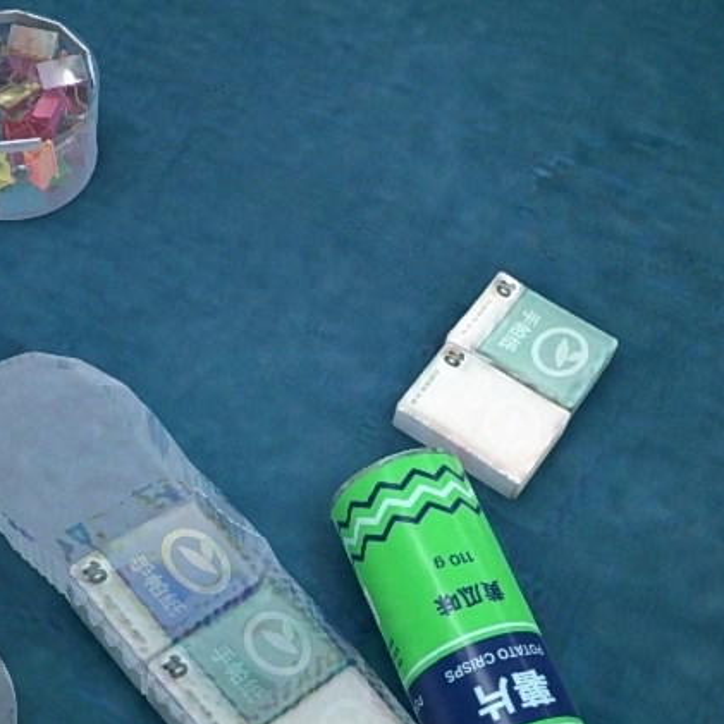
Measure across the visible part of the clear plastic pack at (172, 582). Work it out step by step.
True size ≈ 8.9 cm
Edges: (101, 644), (247, 519)
Apparent size = √((247 - 101)² + (644 - 519)²) = 192 px
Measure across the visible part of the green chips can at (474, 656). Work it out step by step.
True size ≈ 6.5 cm
Edges: (405, 689), (538, 626)
Apparent size = √((538 - 405)² + (689 - 626)²) = 147 px
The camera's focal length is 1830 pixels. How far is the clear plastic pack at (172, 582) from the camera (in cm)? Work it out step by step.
Depth = focal length × true size / apparent size = 1830 × 8.9 / 192 = 84.8 cm
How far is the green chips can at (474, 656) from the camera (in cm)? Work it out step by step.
Depth = focal length × true size / apparent size = 1830 × 6.5 / 147 = 80.9 cm
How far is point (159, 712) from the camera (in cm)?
83.3
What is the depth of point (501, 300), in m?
0.95
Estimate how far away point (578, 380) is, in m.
0.93
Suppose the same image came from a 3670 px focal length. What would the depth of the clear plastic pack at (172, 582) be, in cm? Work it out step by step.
Depth = focal length × true size / apparent size = 3670 × 8.9 / 192 = 170.1 cm
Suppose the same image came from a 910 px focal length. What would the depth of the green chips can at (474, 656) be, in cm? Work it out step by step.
Depth = focal length × true size / apparent size = 910 × 6.5 / 147 = 40.2 cm
